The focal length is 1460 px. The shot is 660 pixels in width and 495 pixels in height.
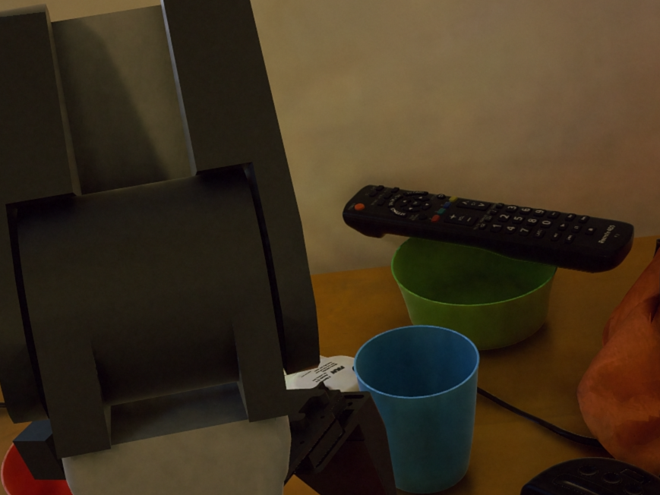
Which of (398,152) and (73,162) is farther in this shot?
(398,152)

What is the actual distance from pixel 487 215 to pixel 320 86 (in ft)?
0.528

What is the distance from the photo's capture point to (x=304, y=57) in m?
1.082

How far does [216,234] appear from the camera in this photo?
40.4 cm

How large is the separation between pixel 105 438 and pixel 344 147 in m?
0.732

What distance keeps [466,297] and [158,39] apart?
659mm

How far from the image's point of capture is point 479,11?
107.5cm

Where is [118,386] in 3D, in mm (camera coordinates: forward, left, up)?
(411, 59, -39)

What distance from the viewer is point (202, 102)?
423 millimetres

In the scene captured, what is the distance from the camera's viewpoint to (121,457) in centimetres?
41.0

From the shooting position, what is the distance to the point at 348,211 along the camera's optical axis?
1.085 m

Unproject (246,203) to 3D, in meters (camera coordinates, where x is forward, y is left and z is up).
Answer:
(0.410, 0.023, 0.012)

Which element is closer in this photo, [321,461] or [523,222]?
[321,461]

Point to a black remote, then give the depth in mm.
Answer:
(532, 235), 1023 mm

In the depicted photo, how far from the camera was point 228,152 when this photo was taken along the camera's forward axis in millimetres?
415

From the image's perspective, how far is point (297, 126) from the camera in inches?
43.69

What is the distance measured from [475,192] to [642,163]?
0.132m
